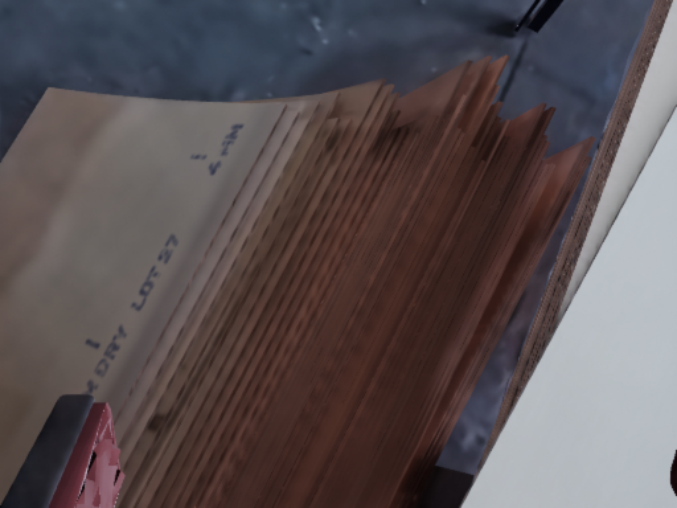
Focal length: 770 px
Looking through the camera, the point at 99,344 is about 87.8 centimeters away.
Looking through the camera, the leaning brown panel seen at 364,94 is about 82.9 centimeters away.
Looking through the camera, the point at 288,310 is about 72.9 centimeters away.
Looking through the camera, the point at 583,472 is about 35.0 centimeters away.
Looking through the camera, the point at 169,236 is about 90.0 centimeters away.
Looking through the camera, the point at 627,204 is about 38.1 centimeters away.
